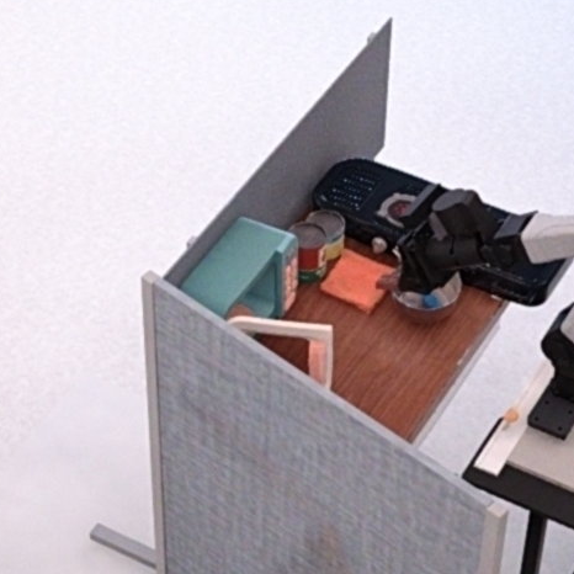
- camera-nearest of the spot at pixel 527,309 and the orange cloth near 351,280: the orange cloth near 351,280
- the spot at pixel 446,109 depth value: 4.9 m
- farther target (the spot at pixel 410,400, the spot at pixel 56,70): the spot at pixel 56,70
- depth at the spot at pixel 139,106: 4.9 m
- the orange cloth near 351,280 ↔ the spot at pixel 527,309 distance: 1.1 m
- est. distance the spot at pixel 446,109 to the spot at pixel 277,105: 0.4 m
